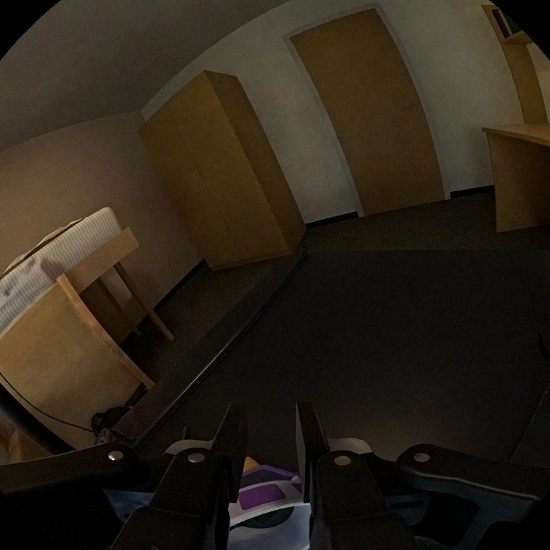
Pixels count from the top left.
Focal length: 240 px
> Guess how far point (215, 362) is from the lens. [cm] Answer in a sentence.
Measured from the camera, point (215, 362) is 33.7 cm away.
> Depth reading at point (98, 242) in cm? Answer in a sentence.
The camera sees point (98, 242) at a depth of 102.4 cm.
> Please tell me the depth of point (230, 539) as seen from the camera. [cm] Answer in a sentence.
From the viewpoint of this photo, point (230, 539) is 9.4 cm away.
> Point (215, 362) and point (49, 296): distance in cm? Answer in a sentence.
The straight-line distance between point (215, 362) and point (49, 296) is 104.5 cm.
> Estimate the real-world distance between point (315, 305) and point (230, 539). [cm] Answer in a sentence.
Point (315, 305) and point (230, 539) are 32.6 cm apart.
